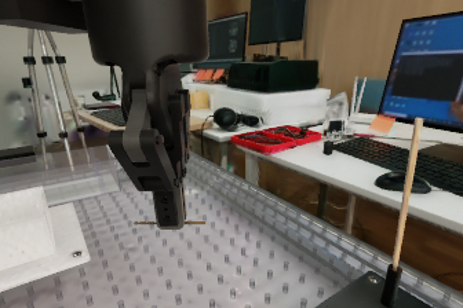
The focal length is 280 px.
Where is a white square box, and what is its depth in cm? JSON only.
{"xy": [4, 242], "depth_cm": 31.5}
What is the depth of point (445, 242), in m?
1.616
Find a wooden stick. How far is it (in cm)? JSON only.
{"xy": [403, 213], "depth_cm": 24.0}
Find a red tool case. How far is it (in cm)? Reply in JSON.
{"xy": [270, 138], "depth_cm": 106.0}
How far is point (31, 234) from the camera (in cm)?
32.7
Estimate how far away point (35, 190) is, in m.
0.409
